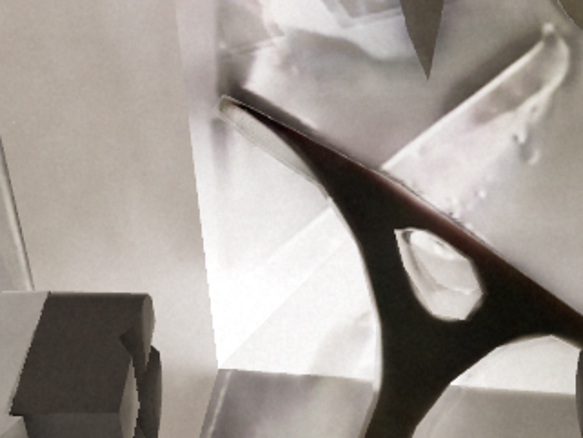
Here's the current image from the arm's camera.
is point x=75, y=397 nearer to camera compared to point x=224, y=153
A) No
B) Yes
B) Yes
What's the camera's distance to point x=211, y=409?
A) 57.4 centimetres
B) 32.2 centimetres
A) 57.4 centimetres
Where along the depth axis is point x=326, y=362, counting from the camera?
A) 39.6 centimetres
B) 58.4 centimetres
B) 58.4 centimetres
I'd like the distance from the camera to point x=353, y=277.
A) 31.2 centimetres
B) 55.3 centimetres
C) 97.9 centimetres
B) 55.3 centimetres
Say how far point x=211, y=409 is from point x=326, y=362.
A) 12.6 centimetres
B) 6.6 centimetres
B) 6.6 centimetres
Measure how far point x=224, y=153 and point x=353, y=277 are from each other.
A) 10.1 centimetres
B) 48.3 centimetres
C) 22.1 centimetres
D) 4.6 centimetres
A) 10.1 centimetres
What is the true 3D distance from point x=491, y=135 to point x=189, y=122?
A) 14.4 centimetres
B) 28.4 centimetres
A) 14.4 centimetres
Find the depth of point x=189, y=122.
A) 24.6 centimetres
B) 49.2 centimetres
B) 49.2 centimetres
